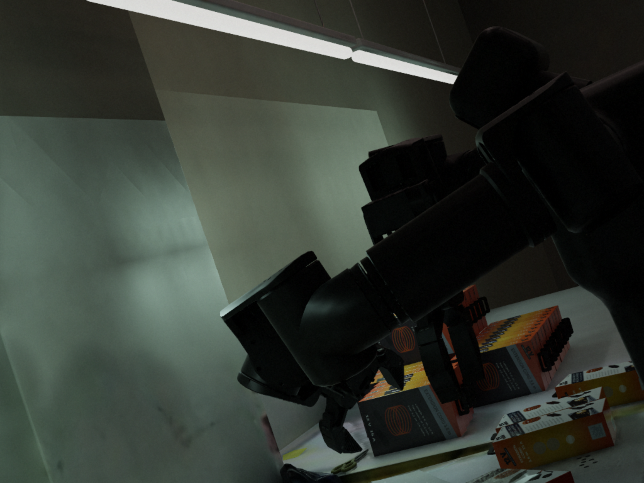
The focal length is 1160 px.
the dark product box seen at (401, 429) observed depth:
2.02 metres
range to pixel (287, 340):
1.16 metres
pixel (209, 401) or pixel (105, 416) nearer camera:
pixel (105, 416)
